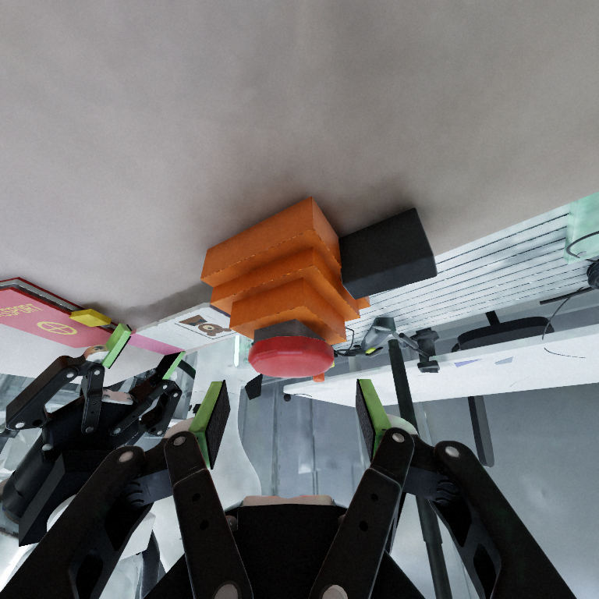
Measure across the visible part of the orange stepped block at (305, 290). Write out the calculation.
Real size ≈ 13.5 cm
Endpoints: (230, 329), (424, 229)
Size in the image = √((424 - 230)² + (329 - 229)²) = 218 px
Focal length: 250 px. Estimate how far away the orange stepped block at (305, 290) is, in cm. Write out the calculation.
Depth = focal length · real size / size in the image = 250 · 13.5 / 218 = 15.5 cm
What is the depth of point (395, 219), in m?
0.161
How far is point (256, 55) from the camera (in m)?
0.098
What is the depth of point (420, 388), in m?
0.940
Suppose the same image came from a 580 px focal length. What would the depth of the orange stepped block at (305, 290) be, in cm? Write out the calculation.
Depth = focal length · real size / size in the image = 580 · 13.5 / 218 = 35.9 cm
